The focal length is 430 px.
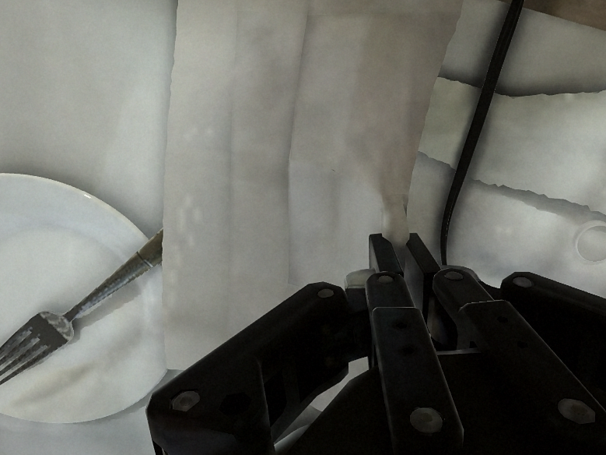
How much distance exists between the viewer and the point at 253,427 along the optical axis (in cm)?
7.8

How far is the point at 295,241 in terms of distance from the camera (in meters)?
0.233

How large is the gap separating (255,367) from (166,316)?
188 millimetres

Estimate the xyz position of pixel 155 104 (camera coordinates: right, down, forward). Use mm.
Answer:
(-83, -70, 248)

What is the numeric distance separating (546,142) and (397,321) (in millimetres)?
188

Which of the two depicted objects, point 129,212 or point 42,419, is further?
point 42,419

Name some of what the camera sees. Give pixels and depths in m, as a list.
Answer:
- silver fork (146, 257): 0.257 m
- bottle cap (597, 238): 0.244 m

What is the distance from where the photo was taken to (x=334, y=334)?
4.74 inches

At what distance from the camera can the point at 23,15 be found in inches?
9.21

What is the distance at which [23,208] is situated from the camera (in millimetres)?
262

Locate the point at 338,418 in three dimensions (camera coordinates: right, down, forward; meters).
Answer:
(0.007, 0.036, 0.080)

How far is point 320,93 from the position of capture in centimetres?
20.2

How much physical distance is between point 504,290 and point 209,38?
187 millimetres

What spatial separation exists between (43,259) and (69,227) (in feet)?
0.098

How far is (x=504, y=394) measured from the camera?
0.082m

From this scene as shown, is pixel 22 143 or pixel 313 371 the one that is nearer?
pixel 313 371

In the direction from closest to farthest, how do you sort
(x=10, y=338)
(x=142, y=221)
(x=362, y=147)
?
(x=362, y=147), (x=142, y=221), (x=10, y=338)

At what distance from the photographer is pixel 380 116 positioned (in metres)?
0.176
